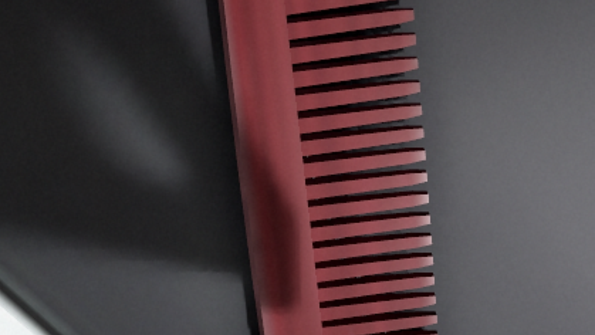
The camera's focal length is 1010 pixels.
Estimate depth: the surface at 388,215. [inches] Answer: 5.2in.
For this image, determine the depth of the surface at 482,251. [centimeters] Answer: 13.7cm.
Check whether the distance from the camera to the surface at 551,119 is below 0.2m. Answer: Yes.
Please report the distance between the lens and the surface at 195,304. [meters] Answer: 0.138m.
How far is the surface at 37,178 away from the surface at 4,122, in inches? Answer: 0.3in.
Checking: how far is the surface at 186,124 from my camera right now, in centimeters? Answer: 12.8cm.
